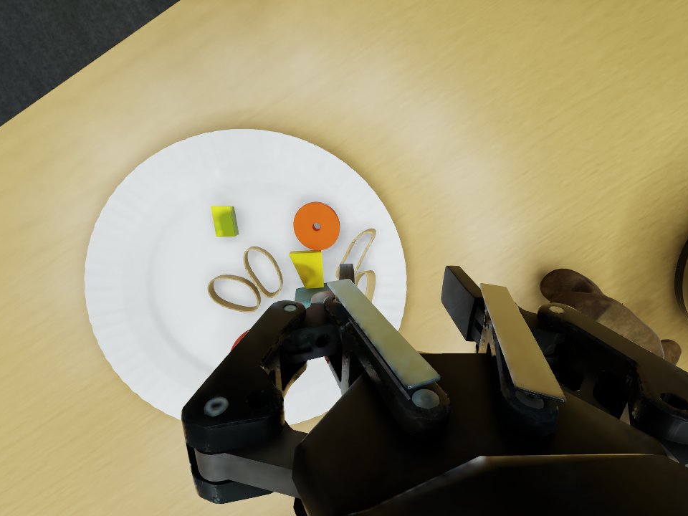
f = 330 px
The rubber band near <249, 268> is at a depth of 9.6 in.
The distance from the spot at <285, 44> to the orange disc near <303, 228> is 5.2 in.
The camera sees the orange disc near <303, 228> at a depth of 9.3 in.
Looking through the camera, the spot at <242, 226> is about 9.6 in away.
The camera depth at the spot at <445, 354> is 4.0 in.
In camera coordinates, the spot at <147, 499> has a depth of 10.7 in.
The spot at <489, 281> appears at a camera distance of 10.7 in.
From the lens, the spot at <46, 169> is about 9.0 in away.
